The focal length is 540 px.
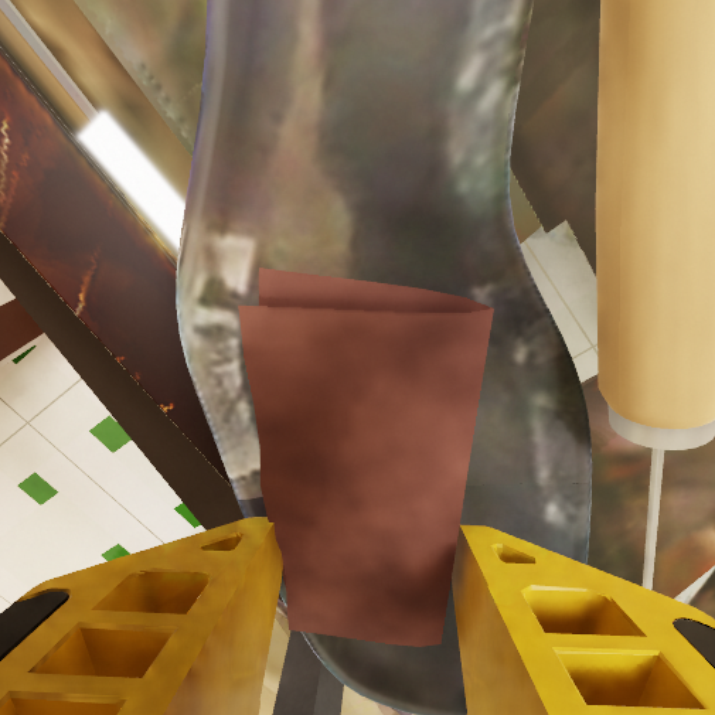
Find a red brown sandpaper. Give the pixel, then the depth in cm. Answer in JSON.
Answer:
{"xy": [350, 496], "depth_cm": 8.3}

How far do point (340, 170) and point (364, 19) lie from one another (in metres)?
0.021

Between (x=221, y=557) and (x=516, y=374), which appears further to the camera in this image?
(x=516, y=374)

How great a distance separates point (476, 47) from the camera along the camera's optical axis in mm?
75

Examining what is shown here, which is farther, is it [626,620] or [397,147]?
[397,147]

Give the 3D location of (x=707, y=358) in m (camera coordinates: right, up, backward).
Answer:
(0.052, 0.000, -0.081)

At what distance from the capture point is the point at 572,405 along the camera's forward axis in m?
0.106

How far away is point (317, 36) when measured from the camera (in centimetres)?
7.6

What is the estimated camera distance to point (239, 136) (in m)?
0.084

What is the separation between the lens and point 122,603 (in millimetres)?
70

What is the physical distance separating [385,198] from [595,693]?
0.074 meters

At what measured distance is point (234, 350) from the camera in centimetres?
10.8

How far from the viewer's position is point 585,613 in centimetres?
7.2

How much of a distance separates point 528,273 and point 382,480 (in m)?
0.044

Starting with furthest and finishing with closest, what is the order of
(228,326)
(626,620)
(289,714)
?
(289,714)
(228,326)
(626,620)

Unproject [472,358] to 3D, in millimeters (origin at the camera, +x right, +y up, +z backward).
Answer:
(14, 0, -66)

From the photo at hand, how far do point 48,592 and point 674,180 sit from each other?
96 mm

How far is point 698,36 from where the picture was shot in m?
0.064
